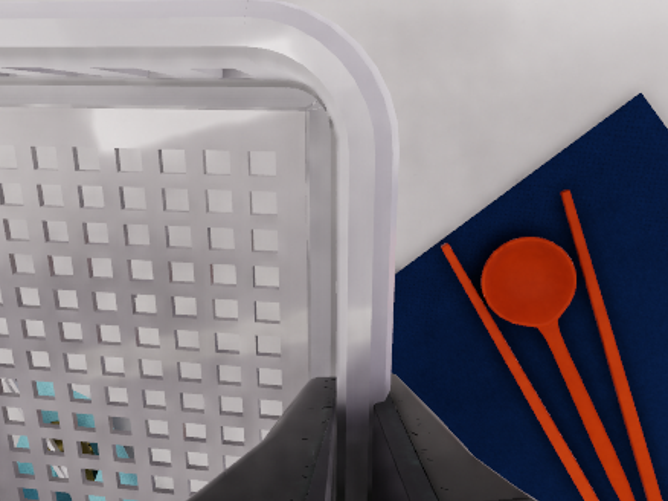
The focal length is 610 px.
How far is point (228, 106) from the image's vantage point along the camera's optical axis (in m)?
0.109

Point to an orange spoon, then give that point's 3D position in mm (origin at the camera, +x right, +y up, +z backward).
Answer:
[534,269], at (95, -9, -290)

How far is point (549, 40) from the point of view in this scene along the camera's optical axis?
264 mm

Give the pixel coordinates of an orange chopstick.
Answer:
[619, 371]

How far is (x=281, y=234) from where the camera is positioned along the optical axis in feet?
0.375

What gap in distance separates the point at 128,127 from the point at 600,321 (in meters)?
0.247

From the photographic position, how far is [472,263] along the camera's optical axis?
29.6 centimetres

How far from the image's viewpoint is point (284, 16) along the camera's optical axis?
0.225 ft

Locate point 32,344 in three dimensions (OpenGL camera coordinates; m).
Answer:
(-0.065, -0.020, -0.130)

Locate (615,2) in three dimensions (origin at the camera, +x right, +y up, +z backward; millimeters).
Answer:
(117, 103, -256)

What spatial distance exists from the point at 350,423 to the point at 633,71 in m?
0.242

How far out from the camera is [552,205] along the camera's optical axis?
28.1 cm

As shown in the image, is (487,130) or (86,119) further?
(487,130)

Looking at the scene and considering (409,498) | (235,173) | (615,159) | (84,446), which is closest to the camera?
(409,498)

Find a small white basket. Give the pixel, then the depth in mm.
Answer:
(197, 98), 111 mm

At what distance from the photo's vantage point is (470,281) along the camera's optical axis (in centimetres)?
29.4

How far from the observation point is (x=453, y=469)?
6.1cm

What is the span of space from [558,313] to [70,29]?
261 mm

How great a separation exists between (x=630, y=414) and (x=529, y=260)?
0.307ft

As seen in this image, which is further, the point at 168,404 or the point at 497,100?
the point at 497,100
